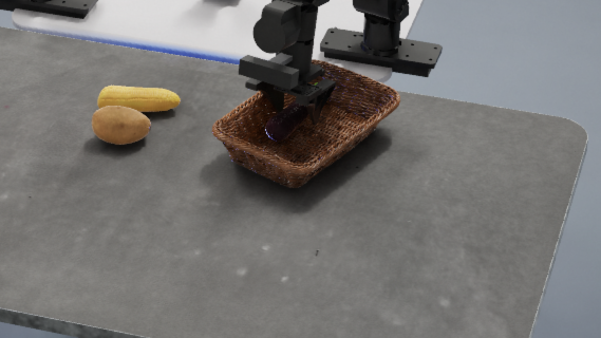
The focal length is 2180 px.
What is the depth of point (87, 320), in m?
3.064
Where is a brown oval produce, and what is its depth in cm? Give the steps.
Location: (118, 132)
Edge pixels: (91, 125), (150, 125)
Span in pixels = 150 - 91 = 59 px
Real span ≈ 9.3 cm
Depth = focal length · real span / span in pixels = 2180 · 9.3 / 59 = 343.6 cm
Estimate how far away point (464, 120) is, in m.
3.527
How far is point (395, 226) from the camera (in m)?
3.272
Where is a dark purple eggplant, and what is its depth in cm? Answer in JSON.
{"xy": [289, 124], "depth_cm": 343.0}
